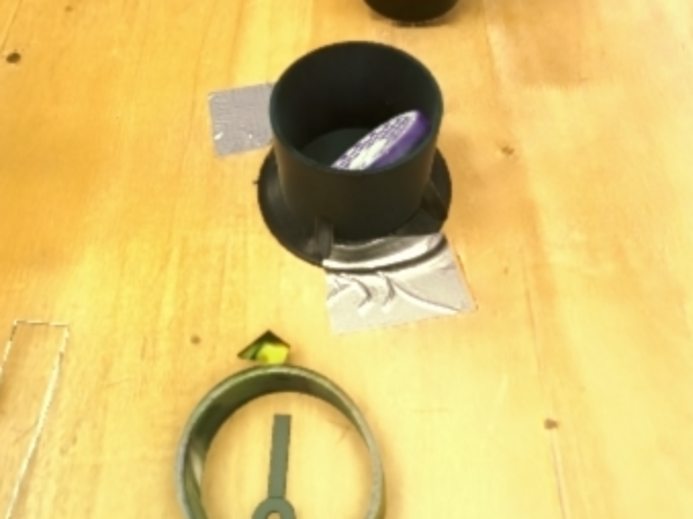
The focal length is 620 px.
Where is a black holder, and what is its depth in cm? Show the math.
Location: (393, 236)
Edges: (314, 49), (367, 328)
Apparent size = √((367 - 314)² + (328 - 49)²) = 284 px
Real size ≈ 13.8 cm
Distance from the camera = focal length · real size / apparent size = 620 · 13.8 / 284 = 30.1 cm
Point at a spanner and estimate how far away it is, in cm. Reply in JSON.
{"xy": [283, 436], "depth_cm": 27.2}
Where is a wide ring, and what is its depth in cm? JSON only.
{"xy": [334, 395], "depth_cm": 26.2}
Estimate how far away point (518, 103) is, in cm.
37.2
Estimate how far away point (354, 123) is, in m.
0.351
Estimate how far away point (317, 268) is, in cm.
31.5
